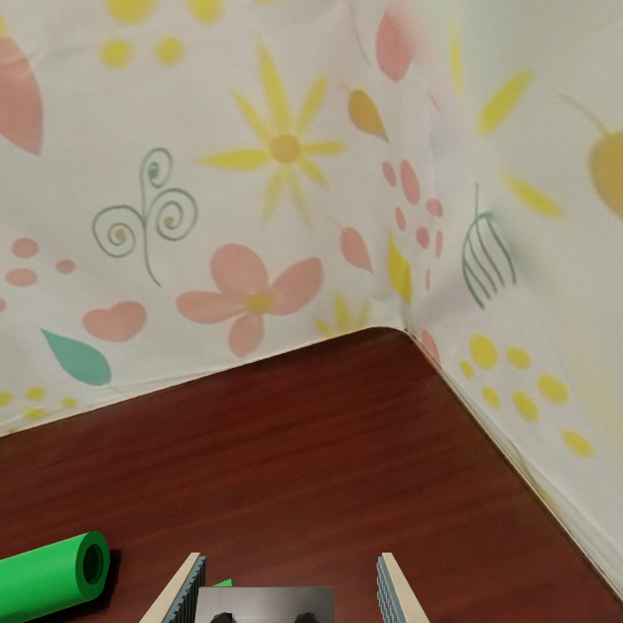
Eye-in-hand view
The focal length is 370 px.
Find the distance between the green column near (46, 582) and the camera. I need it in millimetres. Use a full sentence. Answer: Measured from the camera, the green column near (46, 582) is 244 millimetres away.
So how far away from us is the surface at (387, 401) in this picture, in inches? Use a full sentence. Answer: From the lens, the surface at (387, 401) is about 14.4 inches away.
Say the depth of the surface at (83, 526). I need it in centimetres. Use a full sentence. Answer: The distance from the camera to the surface at (83, 526) is 31.5 centimetres.
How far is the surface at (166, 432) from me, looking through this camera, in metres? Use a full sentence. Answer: Looking through the camera, the surface at (166, 432) is about 0.390 metres away.
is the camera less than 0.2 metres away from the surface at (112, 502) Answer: No
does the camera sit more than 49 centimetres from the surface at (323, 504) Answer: No
